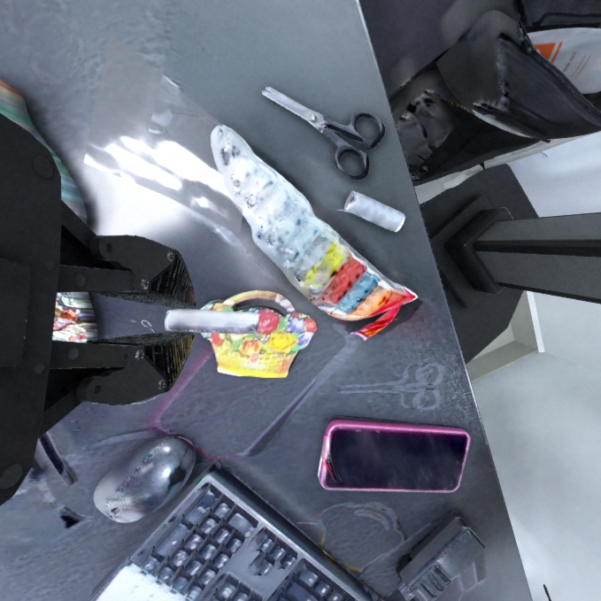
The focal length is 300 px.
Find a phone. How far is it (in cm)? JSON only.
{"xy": [394, 469], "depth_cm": 34.0}
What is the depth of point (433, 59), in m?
0.343
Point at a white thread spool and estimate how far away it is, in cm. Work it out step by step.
Location: (172, 319)
Endpoints: (164, 319), (258, 323)
Size in the image = sqrt((258 - 164)^2 + (323 - 319)^2) = 94 px
Actual size ≈ 5.8 cm
Distance from the camera = focal length * actual size / size in the image = 300 * 5.8 / 94 = 18.5 cm
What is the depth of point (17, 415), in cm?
6.3
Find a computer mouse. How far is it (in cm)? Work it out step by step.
Location: (161, 477)
Endpoints: (129, 455), (165, 503)
Size in the image = sqrt((165 - 129)^2 + (503 - 455)^2) = 60 px
Actual size ≈ 5.8 cm
Distance from the camera = focal length * actual size / size in the image = 300 * 5.8 / 60 = 29.0 cm
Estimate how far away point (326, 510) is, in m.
0.355
